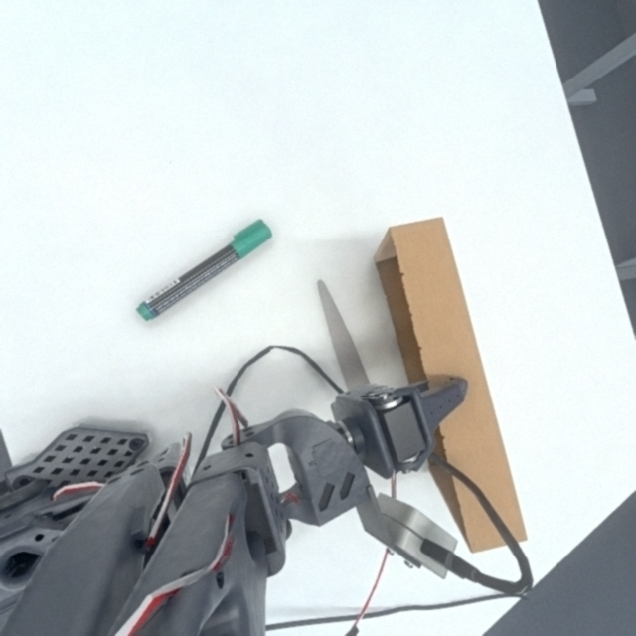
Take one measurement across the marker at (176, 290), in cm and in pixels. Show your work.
Physical size ≈ 9.5 cm
Opposite edges: (141, 315), (236, 251)
Apparent size = √((236 − 141)² + (315 − 251)²) = 115 px
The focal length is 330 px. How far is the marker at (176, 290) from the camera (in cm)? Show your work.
Distance from the camera = focal length × physical size ÷ apparent size = 330 × 9.5 ÷ 115 = 27.3 cm
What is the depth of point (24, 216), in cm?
25.3
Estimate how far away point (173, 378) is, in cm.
28.1
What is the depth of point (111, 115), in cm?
28.2
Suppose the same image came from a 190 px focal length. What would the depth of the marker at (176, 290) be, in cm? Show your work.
Distance from the camera = focal length × physical size ÷ apparent size = 190 × 9.5 ÷ 115 = 15.7 cm
